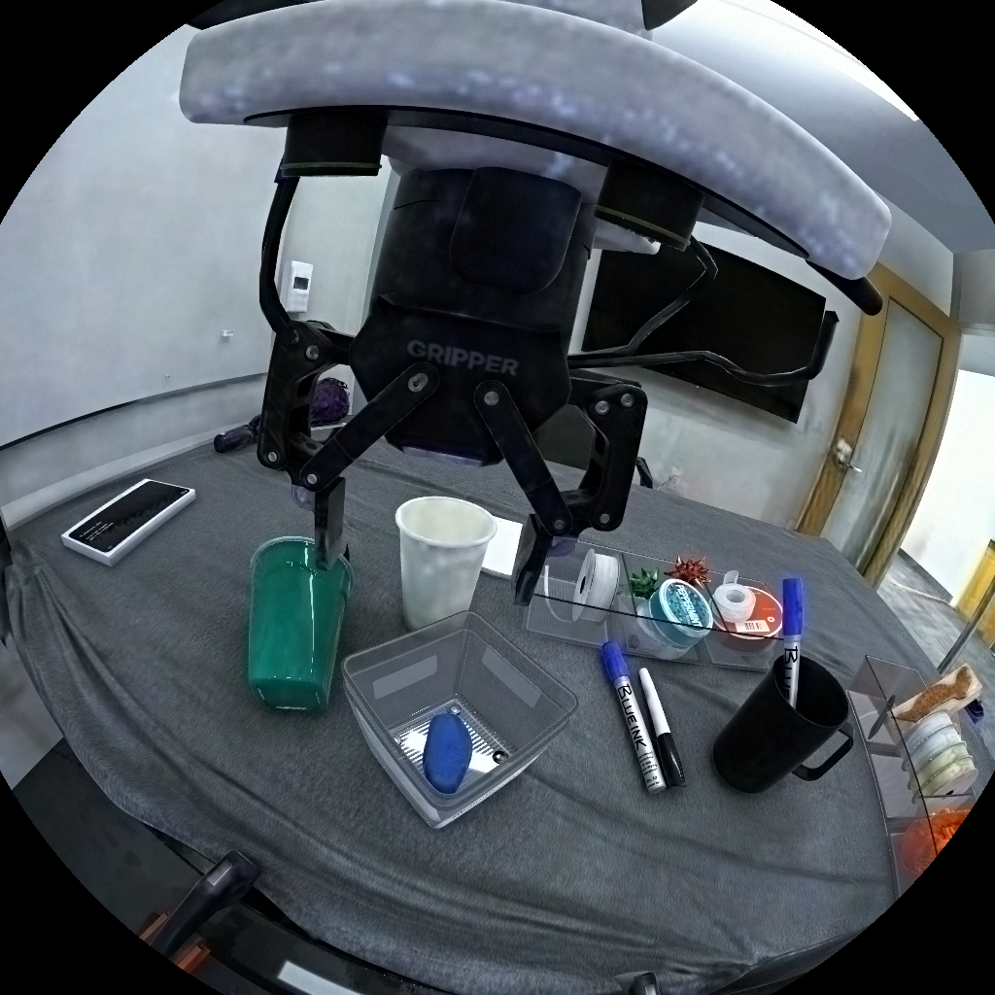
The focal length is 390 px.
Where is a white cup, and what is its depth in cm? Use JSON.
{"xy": [434, 561], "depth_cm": 30.3}
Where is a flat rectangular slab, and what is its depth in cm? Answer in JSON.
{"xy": [128, 522], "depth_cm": 34.7}
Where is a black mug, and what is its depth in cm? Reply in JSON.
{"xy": [769, 743], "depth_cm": 19.7}
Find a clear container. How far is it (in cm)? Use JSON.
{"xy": [427, 677], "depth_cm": 24.7}
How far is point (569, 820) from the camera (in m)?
0.20
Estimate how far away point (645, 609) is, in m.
0.41
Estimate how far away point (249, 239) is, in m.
0.57
